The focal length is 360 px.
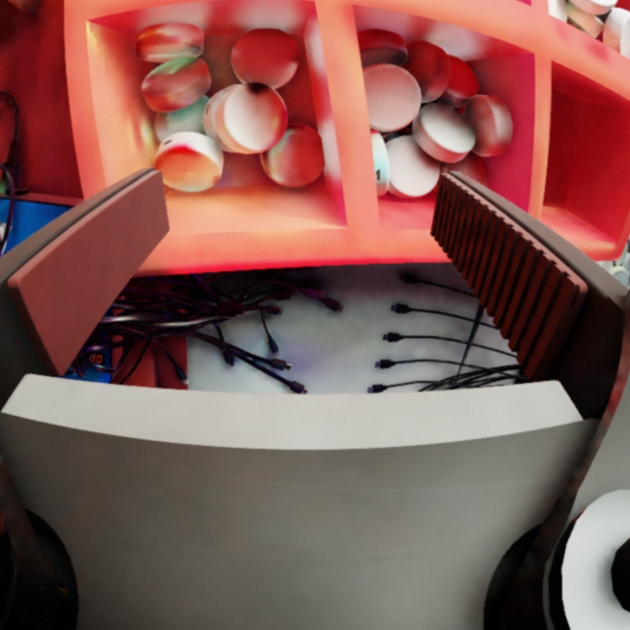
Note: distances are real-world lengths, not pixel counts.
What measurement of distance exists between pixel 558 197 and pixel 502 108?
174 mm

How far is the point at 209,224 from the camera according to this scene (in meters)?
0.197

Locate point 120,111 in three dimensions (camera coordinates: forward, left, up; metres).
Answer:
(0.174, 0.122, 0.126)

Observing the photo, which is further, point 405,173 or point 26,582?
point 405,173

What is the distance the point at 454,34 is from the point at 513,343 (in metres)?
0.214

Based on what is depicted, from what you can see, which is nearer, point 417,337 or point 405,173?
point 405,173

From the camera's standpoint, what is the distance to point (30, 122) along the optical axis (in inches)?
8.47

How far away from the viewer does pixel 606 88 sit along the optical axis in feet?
0.540

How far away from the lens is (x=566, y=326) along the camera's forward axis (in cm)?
4.9

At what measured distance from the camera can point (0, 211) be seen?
0.664ft

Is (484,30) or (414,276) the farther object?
(414,276)

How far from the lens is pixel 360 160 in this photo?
0.605ft

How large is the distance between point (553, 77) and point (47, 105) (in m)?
0.431

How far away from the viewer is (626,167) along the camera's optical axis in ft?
0.723

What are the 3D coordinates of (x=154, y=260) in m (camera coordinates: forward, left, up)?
(0.185, 0.090, 0.030)

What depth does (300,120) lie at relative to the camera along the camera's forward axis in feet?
0.811

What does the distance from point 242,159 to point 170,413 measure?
0.872 ft
